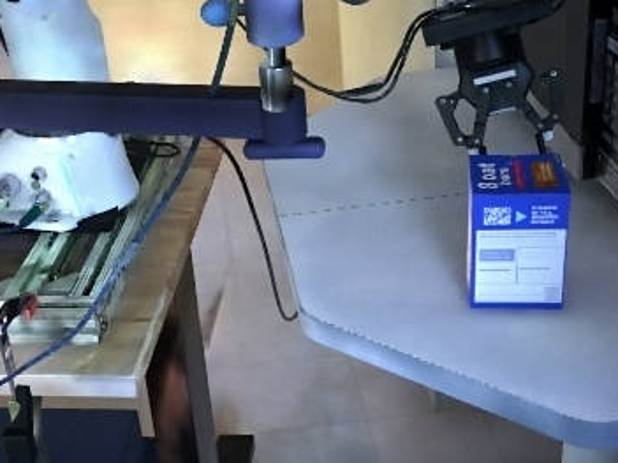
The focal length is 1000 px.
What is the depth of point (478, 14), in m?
1.025
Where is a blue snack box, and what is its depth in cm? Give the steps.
Location: (509, 273)
Edge pixels: (516, 307), (519, 155)
Size in pixels = √((519 − 516)² + (307 − 155)²) = 152 px
Physical size ≈ 16.0 cm
Depth = focal length × physical size ÷ size in pixels = 1000 × 16.0 ÷ 152 = 105.3 cm
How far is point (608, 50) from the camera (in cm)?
114.7
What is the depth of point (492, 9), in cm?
101.6
